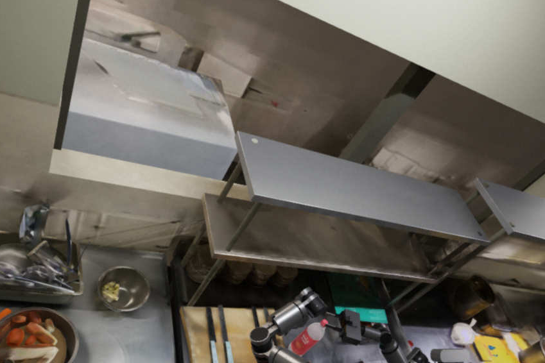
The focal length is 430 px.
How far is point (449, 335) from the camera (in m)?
2.804
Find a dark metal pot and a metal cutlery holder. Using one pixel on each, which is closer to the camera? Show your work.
Dark metal pot: at (466, 299), depth ~ 287.8 cm
Metal cutlery holder: at (19, 255), depth ~ 158.5 cm
Comparison: 158.5 < 287.8
Closer to the camera: metal cutlery holder
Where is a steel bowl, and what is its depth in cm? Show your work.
Position in the image: (114, 290)
Edge pixels: (96, 288), (150, 288)
Span in pixels = 150 - 96 = 54 px
Physical span ~ 20.9 cm
Depth = focal length * physical span / span in pixels = 430 * 20.9 / 54 = 166.4 cm
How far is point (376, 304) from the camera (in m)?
2.385
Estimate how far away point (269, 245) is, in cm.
175.3
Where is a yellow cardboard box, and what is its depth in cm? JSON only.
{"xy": [506, 358], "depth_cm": 293.8}
